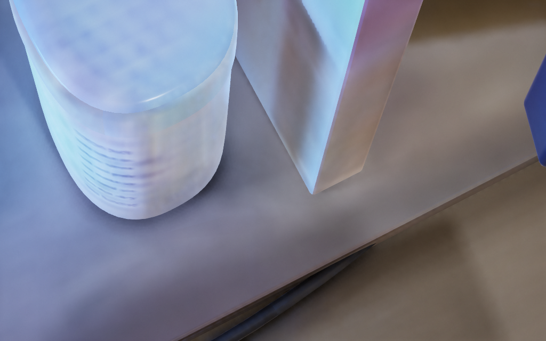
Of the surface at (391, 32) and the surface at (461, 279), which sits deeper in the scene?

the surface at (461, 279)

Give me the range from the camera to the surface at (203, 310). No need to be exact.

47 centimetres

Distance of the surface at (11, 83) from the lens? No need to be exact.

49 centimetres

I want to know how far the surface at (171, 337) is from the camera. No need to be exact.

47 centimetres

